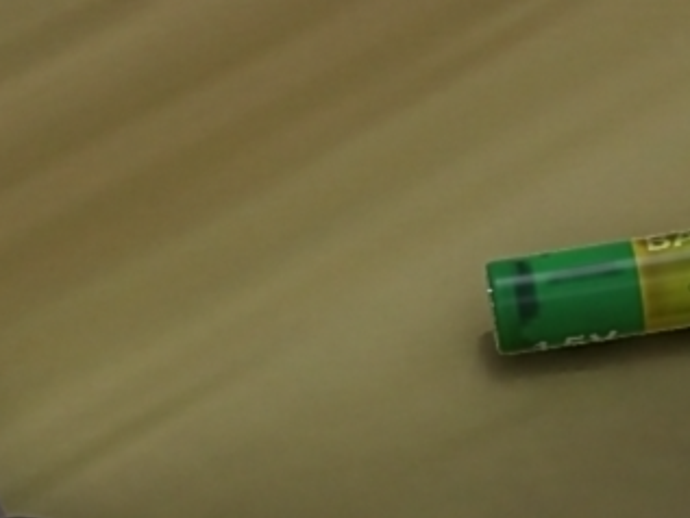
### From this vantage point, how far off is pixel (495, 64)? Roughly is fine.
around 48cm

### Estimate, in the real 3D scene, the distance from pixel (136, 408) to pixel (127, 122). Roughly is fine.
around 6cm

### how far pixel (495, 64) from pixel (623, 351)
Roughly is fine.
around 7cm

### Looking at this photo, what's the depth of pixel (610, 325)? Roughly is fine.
around 42cm

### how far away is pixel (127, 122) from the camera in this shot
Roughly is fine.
around 48cm

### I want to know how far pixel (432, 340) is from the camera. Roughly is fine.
around 43cm

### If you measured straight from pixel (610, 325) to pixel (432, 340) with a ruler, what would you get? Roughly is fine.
around 2cm

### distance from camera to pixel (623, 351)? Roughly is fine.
around 42cm

